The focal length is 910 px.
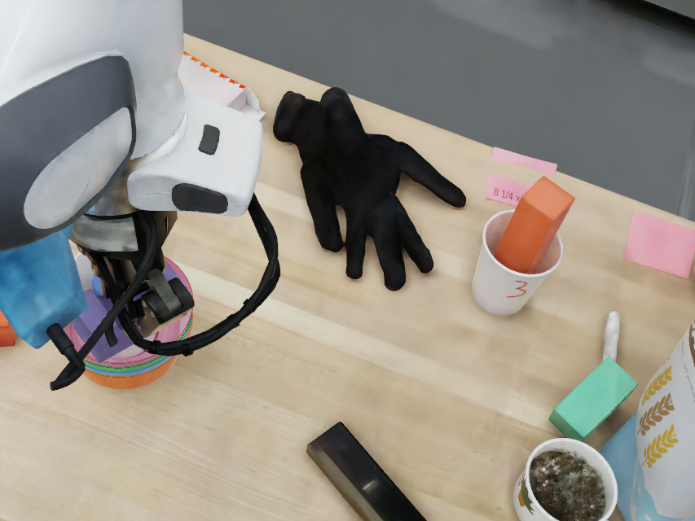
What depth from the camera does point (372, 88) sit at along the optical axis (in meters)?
2.549

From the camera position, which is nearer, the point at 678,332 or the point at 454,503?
the point at 454,503

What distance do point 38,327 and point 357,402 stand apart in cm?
41.8

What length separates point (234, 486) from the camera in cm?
78.9

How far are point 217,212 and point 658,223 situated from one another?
0.661m

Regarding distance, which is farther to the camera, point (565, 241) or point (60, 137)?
point (565, 241)

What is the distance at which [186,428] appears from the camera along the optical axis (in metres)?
0.813

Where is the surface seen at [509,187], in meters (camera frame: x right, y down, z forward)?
(0.184, -0.083, 1.031)

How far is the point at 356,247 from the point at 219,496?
289 mm

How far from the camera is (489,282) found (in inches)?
35.11

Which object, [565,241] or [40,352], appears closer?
[40,352]

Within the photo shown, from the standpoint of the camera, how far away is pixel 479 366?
35.09 inches

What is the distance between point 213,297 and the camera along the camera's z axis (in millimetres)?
895

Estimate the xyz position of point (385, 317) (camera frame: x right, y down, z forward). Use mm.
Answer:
(38, 56, 909)

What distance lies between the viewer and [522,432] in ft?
2.810

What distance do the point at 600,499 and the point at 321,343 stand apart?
29.1 centimetres

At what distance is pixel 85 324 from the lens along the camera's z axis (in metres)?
0.648
